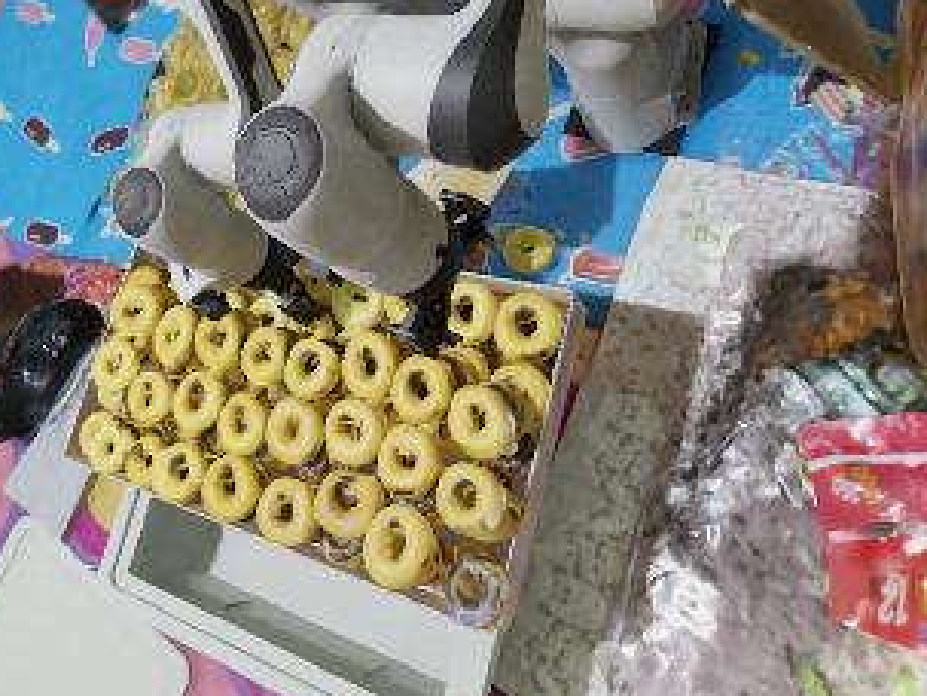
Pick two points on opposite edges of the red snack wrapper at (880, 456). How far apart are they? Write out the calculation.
True size ≈ 11.1 cm
Endpoints: (878, 415), (885, 521)
Apparent size = √((885 - 878)² + (521 - 415)²) = 106 px
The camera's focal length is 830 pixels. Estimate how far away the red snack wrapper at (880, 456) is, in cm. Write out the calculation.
Distance = focal length × true size / apparent size = 830 × 11.1 / 106 = 86.9 cm
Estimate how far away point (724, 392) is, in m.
1.04
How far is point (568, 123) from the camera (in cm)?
123.9
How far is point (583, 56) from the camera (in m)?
1.00
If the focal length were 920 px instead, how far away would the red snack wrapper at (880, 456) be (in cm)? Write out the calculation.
Distance = focal length × true size / apparent size = 920 × 11.1 / 106 = 96.3 cm
